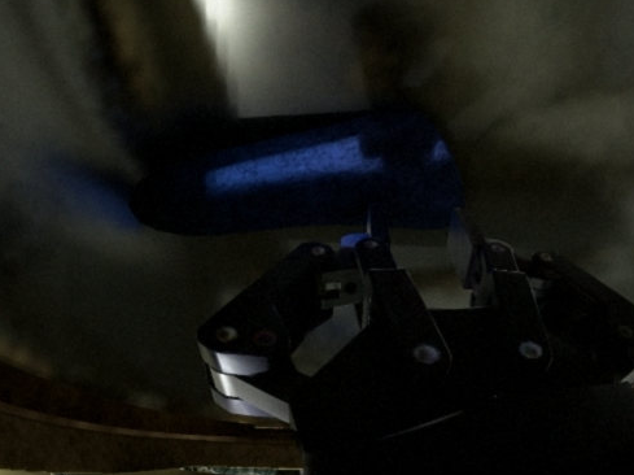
Gripper frame: the spot at column 632, row 97's up/down offset from the tool axis?
A) 7.0 cm up
B) 7.0 cm down
=> A)
Gripper frame: the spot at column 188, row 286's up/down offset from the tool axis?
A) 5.4 cm up
B) 5.4 cm down
=> B)
Gripper frame: the spot at column 376, row 113's up/down offset from the tool axis?
A) 5.2 cm down
B) 5.2 cm up
=> B)
In which direction and by how much should the end effector translate sideways to align with the spot at column 188, row 286?
A) 13.5 cm right
B) 13.5 cm left
=> B)
Tell me the sideways offset of the spot at column 376, row 113 relative to the end effector.
A) 2.0 cm right
B) 2.0 cm left
=> B)
You're trying to reach the spot at column 632, row 97. Move left or right?
A) right
B) left
=> A)
What's the remaining forward stroke to the spot at column 376, row 113?
=> 0.6 cm
